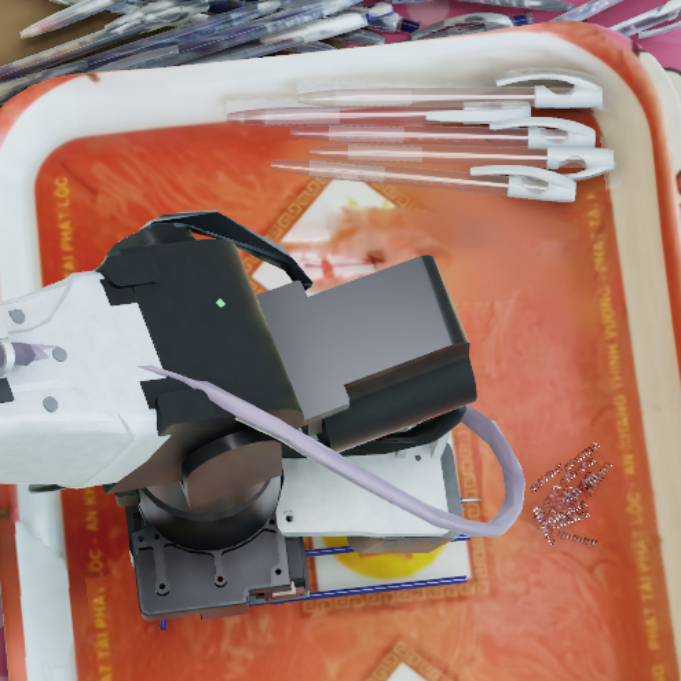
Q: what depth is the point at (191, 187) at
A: 4.9 ft
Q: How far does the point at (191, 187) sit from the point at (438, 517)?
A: 1.3 ft
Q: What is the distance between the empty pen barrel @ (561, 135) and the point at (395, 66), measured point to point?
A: 0.3 ft
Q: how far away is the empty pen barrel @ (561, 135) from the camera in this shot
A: 4.9 ft
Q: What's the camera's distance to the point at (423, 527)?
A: 4.2 ft
